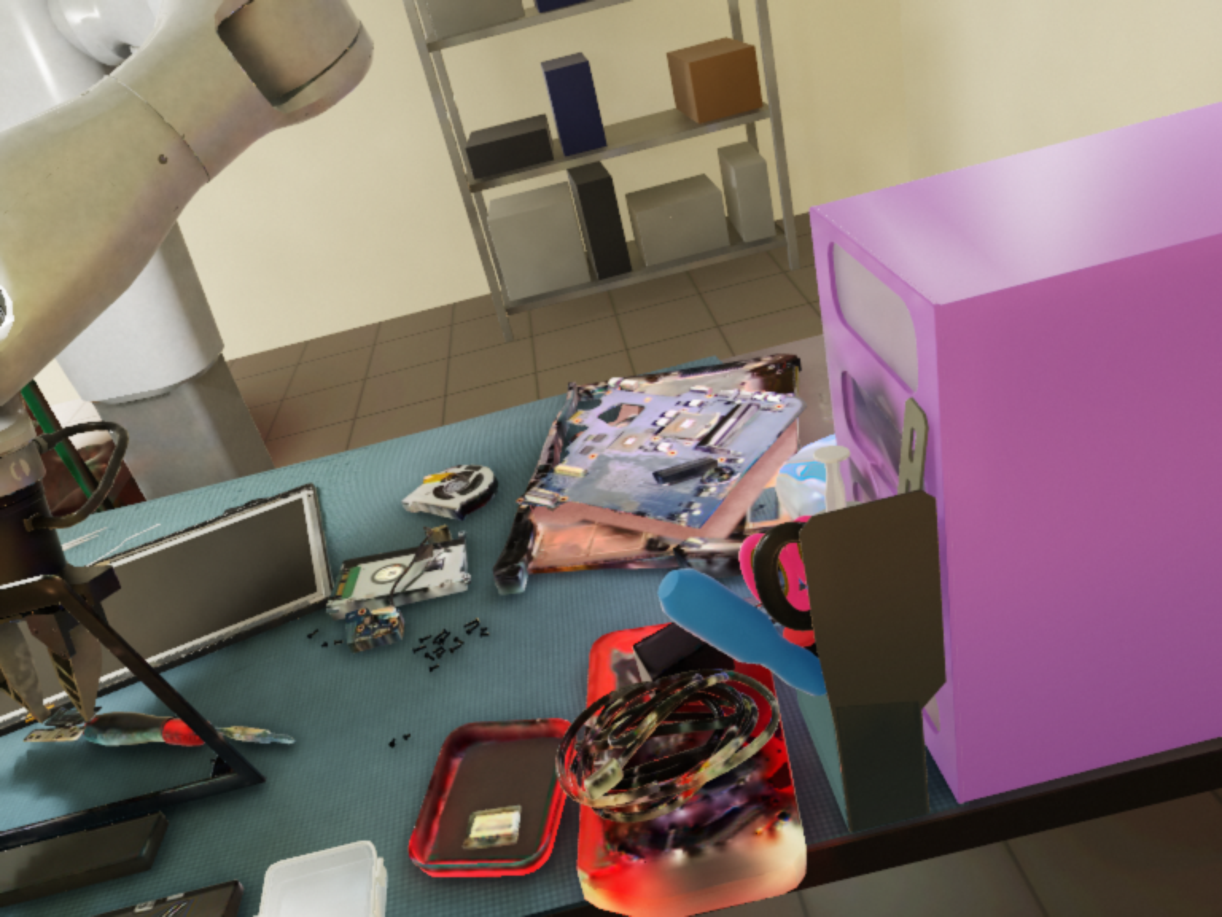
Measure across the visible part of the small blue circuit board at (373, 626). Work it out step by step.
True size ≈ 4.3 cm
Edge pixels: (347, 633), (403, 619)
Size in the image = √((403 − 347)² + (633 − 619)²) = 58 px
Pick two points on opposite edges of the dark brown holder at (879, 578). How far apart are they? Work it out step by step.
True size ≈ 5.8 cm
Edge pixels: (821, 664), (944, 657)
Size in the image = √((944 − 821)² + (664 − 657)²) = 123 px
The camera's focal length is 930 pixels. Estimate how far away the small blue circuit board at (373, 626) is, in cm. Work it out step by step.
Distance from the camera = focal length × true size / size in the image = 930 × 4.3 / 58 = 68.9 cm
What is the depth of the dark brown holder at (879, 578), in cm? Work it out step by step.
Distance from the camera = focal length × true size / size in the image = 930 × 5.8 / 123 = 43.9 cm
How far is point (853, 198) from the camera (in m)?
0.472
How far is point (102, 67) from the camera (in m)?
0.862
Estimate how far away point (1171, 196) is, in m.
0.384
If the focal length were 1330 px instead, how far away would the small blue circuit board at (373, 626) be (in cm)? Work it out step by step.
Distance from the camera = focal length × true size / size in the image = 1330 × 4.3 / 58 = 98.6 cm
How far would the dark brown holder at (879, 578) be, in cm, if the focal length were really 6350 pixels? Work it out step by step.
Distance from the camera = focal length × true size / size in the image = 6350 × 5.8 / 123 = 299.4 cm
